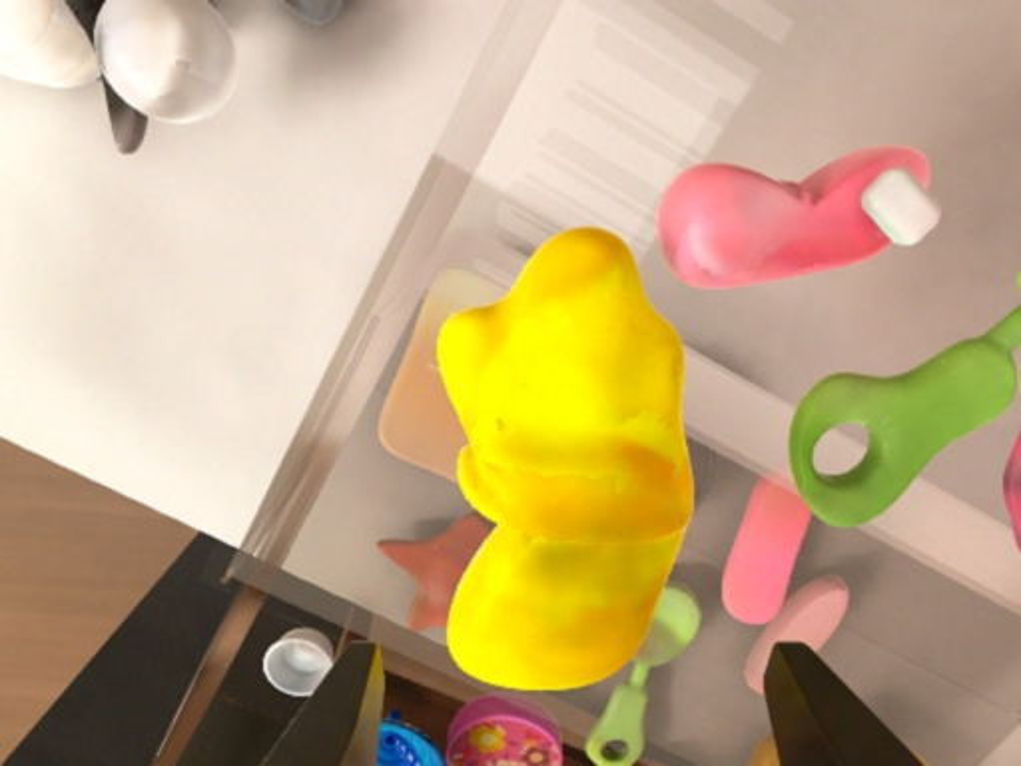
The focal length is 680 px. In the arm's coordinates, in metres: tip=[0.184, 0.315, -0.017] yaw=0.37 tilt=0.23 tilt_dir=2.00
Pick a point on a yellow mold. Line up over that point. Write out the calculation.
Yellow mold: at (537, 403)
Spot straight below the gripper: (566, 589)
Offset right in the picture ≈ -0.005 m
Offset up in the picture ≈ 0.033 m
Picture right, in the arm's axes = (cos(yaw), sin(yaw)) = (cos(0.37), sin(0.37)) = (0.932, 0.362)
Picture up, in the arm's axes = (-sin(yaw), cos(yaw)) = (-0.362, 0.932)
Move = offset right * picture right + offset up * picture up = -0.005 * (0.932, 0.362) + 0.033 * (-0.362, 0.932) = (-0.017, 0.029) m
Target = tip + move = (0.184, 0.315) + (-0.017, 0.029) = (0.167, 0.344) m
Length of the move = sqrt((-0.017)^2 + 0.029^2) = 0.034 m
Lined up to begin with (within 0.02 m)? 0.034 >= 0.02, so no
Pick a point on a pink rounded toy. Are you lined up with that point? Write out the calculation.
Pink rounded toy: at (838, 204)
Spot straight below the gripper: (566, 589)
Offset right in the picture ≈ 0.038 m
Offset up in the picture ≈ 0.065 m
Picture right, in the arm's axes = (cos(yaw), sin(yaw)) = (cos(0.37), sin(0.37)) = (0.932, 0.362)
Picture up, in the arm's axes = (-sin(yaw), cos(yaw)) = (-0.362, 0.932)
Move = offset right * picture right + offset up * picture up = 0.038 * (0.932, 0.362) + 0.065 * (-0.362, 0.932) = (0.012, 0.074) m
Target = tip + move = (0.184, 0.315) + (0.012, 0.074) = (0.196, 0.389) m
Length of the move = sqrt(0.012^2 + 0.074^2) = 0.075 m
Lined up (within 0.02 m)? 0.075 >= 0.02, so no
